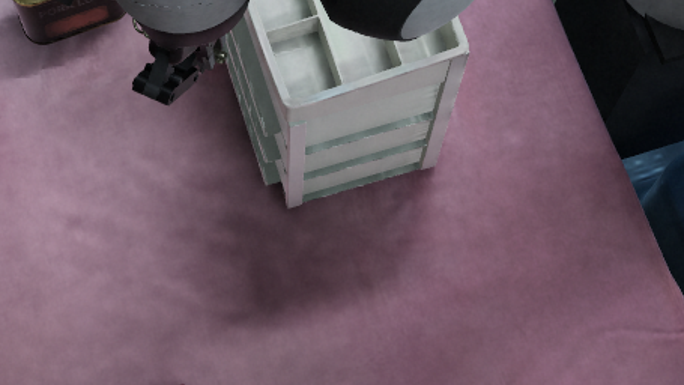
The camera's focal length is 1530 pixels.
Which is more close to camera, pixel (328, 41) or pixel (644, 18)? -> pixel (328, 41)
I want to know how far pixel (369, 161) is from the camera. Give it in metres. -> 1.26
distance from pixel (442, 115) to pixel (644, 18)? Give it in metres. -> 0.27
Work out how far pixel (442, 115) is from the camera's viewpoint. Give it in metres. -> 1.20
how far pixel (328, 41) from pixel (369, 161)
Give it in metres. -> 0.18
